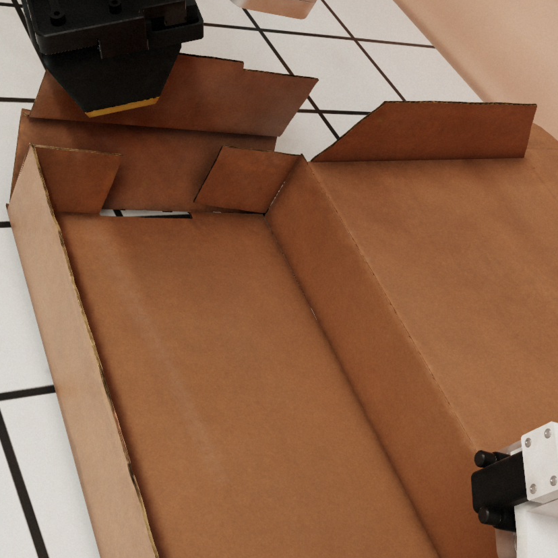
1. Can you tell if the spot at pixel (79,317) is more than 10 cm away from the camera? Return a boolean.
True
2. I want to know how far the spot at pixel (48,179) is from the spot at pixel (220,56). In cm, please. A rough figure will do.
25 cm
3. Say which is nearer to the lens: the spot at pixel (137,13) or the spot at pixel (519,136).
The spot at pixel (137,13)
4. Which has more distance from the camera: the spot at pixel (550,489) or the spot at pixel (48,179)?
The spot at pixel (48,179)
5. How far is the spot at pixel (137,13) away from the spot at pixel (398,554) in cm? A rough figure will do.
26 cm
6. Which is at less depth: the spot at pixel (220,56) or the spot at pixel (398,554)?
The spot at pixel (398,554)
